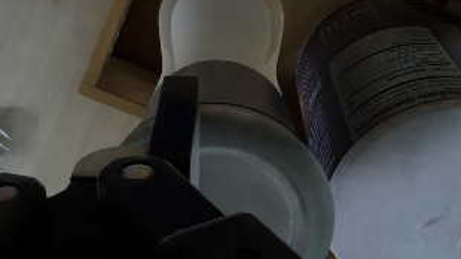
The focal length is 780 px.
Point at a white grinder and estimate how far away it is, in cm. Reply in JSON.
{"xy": [189, 23], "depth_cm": 30.9}
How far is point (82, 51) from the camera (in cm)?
40.0
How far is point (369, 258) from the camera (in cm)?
26.5
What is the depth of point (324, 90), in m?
0.313
